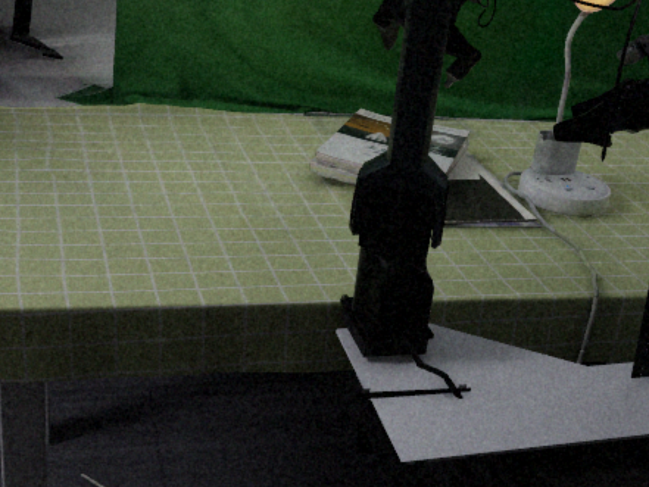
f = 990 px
the white electrical appliance at (561, 193) depth (from camera):
144 centimetres.
the point at (295, 337) → the point at (551, 200) length:
51 centimetres.
sensor-to-point at (477, 131) distance:
175 centimetres.
depth to the point at (233, 261):
119 centimetres.
